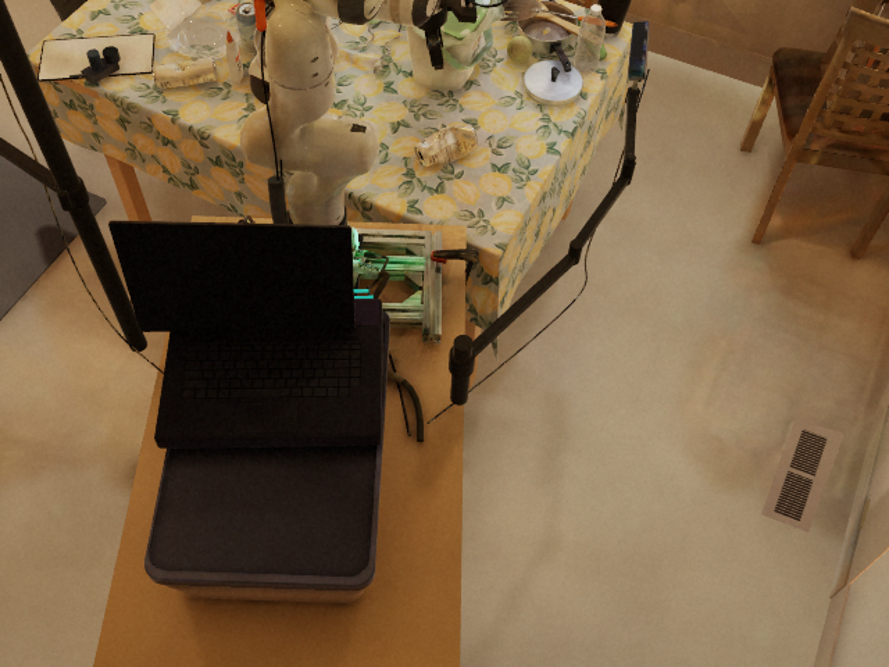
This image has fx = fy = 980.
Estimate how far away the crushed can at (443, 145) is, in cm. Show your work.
True size ≈ 15.0 cm
Edge pixels: (416, 155), (476, 135)
Size in pixels = √((476 − 416)² + (155 − 135)²) = 63 px
Distance from the camera = focal length × true size / size in pixels = 980 × 15.0 / 63 = 233.3 cm
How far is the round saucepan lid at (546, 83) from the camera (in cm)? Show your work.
True size ≈ 15.1 cm
Edge pixels: (524, 83), (583, 83)
Size in pixels = 583 − 524 = 59 px
Distance from the camera = focal length × true size / size in pixels = 980 × 15.1 / 59 = 250.8 cm
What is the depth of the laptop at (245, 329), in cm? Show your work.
True size ≈ 37.1 cm
Edge pixels: (245, 224), (245, 447)
Size in pixels = 447 − 224 = 223 px
Distance from the camera = focal length × true size / size in pixels = 980 × 37.1 / 223 = 163.0 cm
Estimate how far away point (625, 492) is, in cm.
271.6
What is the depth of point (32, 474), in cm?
269.4
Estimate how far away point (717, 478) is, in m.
2.747
